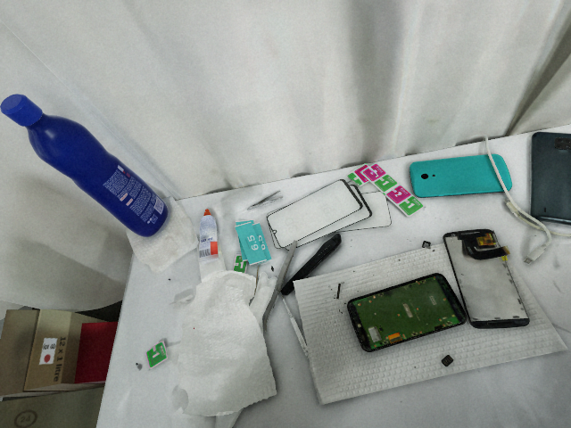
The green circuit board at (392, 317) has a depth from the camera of 394 millimetres.
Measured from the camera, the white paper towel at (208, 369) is 414 millimetres away.
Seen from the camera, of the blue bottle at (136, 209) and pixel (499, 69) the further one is the blue bottle at (136, 209).
